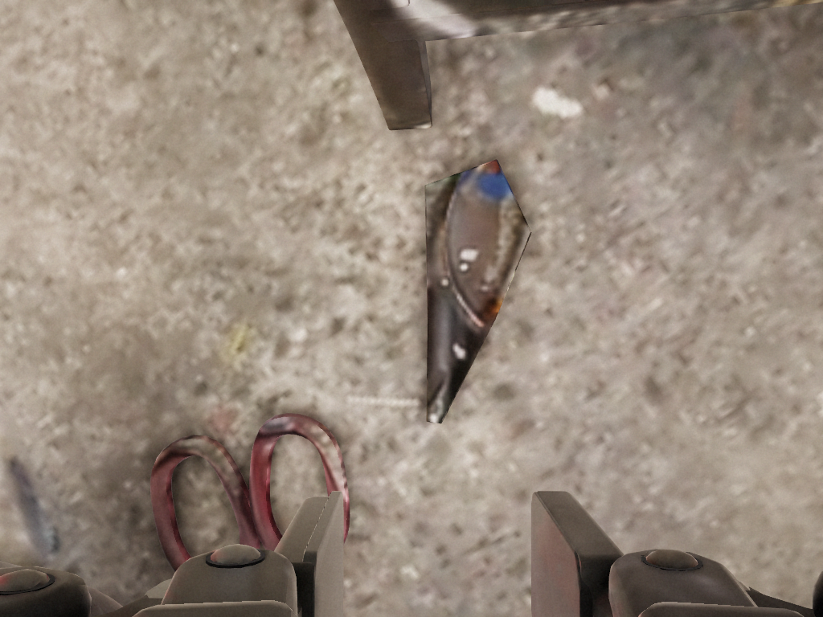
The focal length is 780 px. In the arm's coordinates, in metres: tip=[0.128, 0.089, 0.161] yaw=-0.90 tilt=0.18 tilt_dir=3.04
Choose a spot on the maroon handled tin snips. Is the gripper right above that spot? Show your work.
Maroon handled tin snips: pixel (263, 520)
Going straight down, the gripper lands at: (484, 339)
Gap right in the picture ≈ -0.101 m
Gap up in the picture ≈ -0.086 m
Picture right, in the arm's axes = (cos(yaw), sin(yaw)) = (cos(-0.90), sin(-0.90)) = (0.622, -0.783)
Picture up, in the arm's axes = (-sin(yaw), cos(yaw)) = (0.783, 0.622)
Move = gap right * picture right + gap up * picture up = -0.101 * (0.622, -0.783) + (-0.086) * (0.783, 0.622) = (-0.130, 0.026) m
New position = tip + move = (0.128, 0.089) + (-0.130, 0.026) = (-0.002, 0.115) m
Distance to move = sqrt((-0.130)^2 + 0.026^2) = 0.133 m
Lined up (within 0.02 m)? 0.133 >= 0.02, so no
